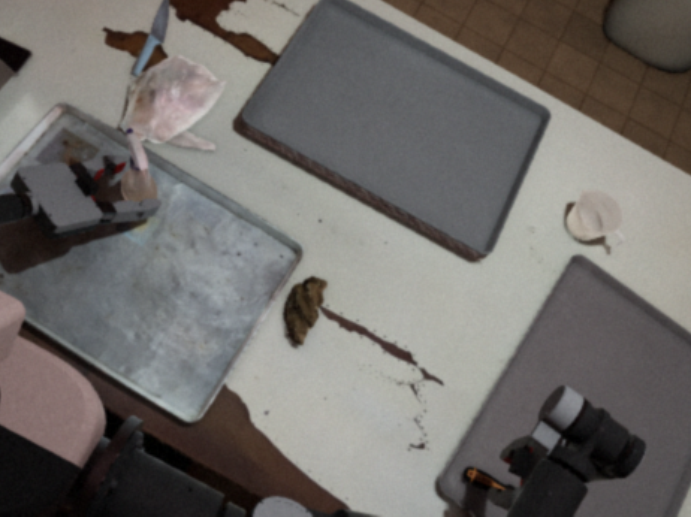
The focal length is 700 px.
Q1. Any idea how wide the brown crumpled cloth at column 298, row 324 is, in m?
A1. Close to 0.08 metres.

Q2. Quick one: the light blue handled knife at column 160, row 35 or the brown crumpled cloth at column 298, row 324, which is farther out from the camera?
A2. The light blue handled knife is more distant.

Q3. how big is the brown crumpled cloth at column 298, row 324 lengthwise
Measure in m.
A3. About 0.15 metres, I think.

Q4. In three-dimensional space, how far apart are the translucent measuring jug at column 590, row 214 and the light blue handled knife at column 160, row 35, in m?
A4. Best guess: 1.14 metres.

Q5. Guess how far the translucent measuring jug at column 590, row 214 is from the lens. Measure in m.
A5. Approximately 1.71 metres.

